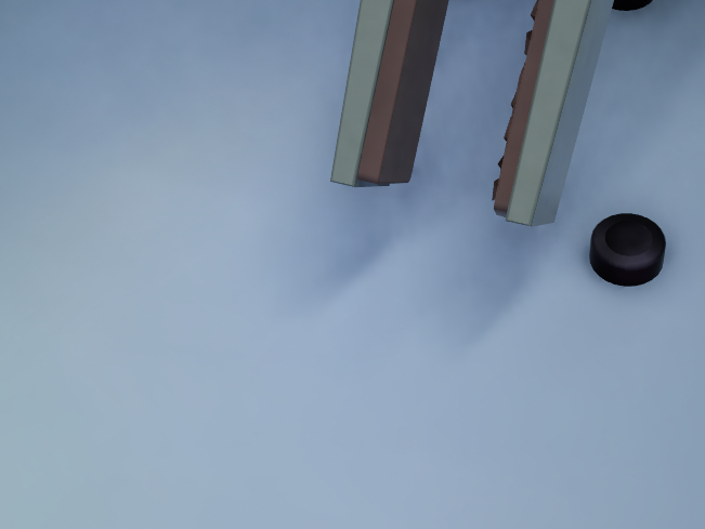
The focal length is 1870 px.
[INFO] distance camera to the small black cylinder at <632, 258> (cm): 27.2
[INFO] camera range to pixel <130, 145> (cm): 29.8
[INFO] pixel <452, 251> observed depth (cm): 28.1
